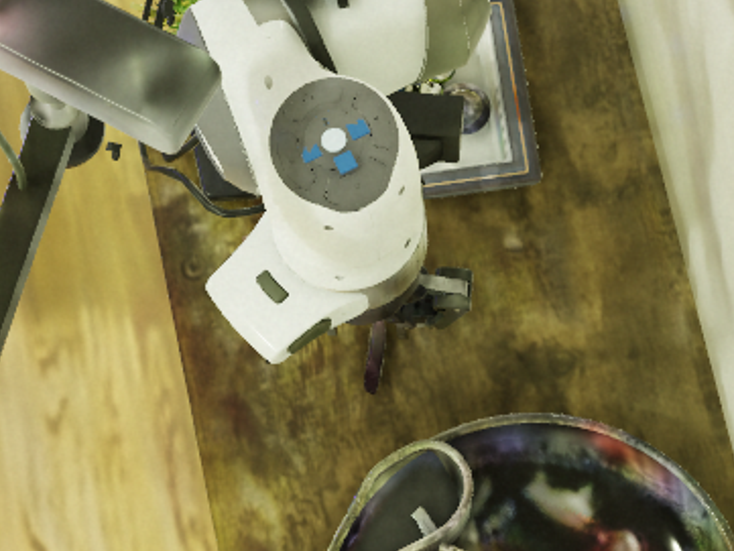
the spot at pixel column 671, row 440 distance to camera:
1.67 meters
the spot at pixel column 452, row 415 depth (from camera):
1.68 meters
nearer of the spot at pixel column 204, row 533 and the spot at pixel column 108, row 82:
the spot at pixel column 108, row 82
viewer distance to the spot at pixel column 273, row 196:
1.35 meters
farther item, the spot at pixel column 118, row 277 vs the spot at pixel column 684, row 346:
the spot at pixel column 118, row 277
